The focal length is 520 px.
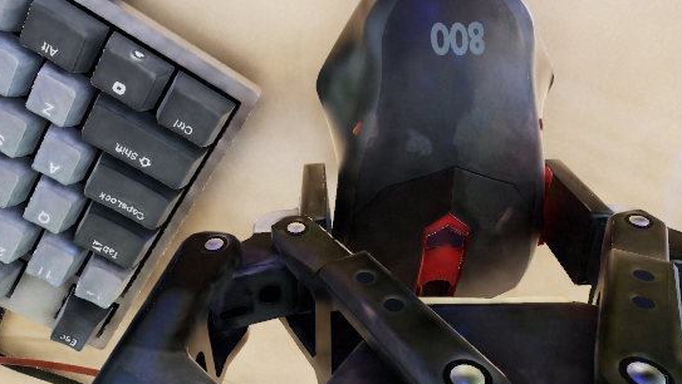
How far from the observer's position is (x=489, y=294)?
177mm

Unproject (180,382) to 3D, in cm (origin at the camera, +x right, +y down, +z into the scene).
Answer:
(-2.5, 3.0, 8.0)

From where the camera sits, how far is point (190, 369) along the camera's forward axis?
82mm

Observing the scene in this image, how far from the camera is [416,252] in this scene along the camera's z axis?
0.486 ft

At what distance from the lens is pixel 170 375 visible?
81mm

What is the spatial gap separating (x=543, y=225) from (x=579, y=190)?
21mm

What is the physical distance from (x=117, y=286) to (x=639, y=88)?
215 millimetres

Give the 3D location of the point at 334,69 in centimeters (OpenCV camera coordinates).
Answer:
(-0.2, -3.5, 14.6)

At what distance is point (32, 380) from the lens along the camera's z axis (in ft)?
0.872

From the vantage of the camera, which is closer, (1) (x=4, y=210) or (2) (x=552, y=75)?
(2) (x=552, y=75)

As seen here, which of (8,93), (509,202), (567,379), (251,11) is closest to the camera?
(567,379)

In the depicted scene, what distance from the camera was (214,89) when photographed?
18.5cm

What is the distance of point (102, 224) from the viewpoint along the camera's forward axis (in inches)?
7.26

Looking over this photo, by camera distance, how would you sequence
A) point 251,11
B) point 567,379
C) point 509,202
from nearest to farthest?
point 567,379
point 509,202
point 251,11

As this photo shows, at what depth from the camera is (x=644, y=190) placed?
0.736 ft

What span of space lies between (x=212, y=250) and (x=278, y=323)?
149mm

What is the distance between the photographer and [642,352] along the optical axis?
79mm

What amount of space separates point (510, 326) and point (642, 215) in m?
0.054

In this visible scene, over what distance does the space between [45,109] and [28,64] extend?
1.5cm

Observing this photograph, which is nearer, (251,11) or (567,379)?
(567,379)

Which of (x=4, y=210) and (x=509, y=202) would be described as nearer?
(x=509, y=202)

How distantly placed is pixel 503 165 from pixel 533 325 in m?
0.053

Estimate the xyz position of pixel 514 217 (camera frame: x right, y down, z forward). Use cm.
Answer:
(4.8, 0.7, 14.6)
